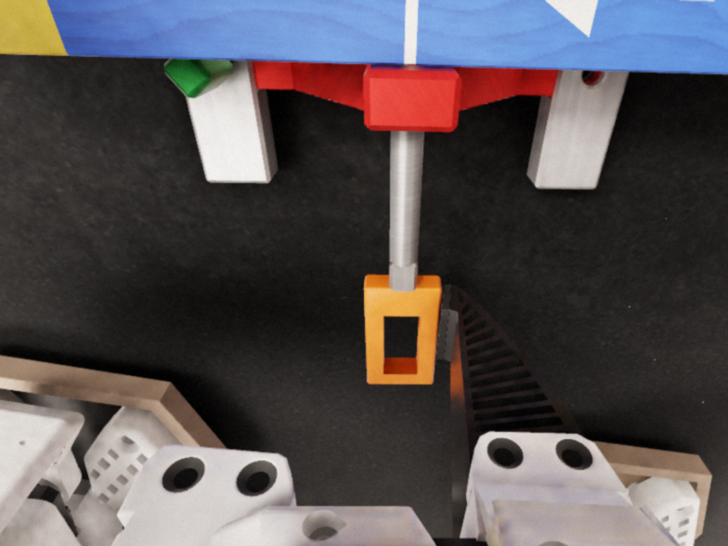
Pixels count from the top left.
Operator: The bar near <590, 113> closer than 9.8 cm to the fingertips? Write 1 for yes and 0 for no.
Robot: 1
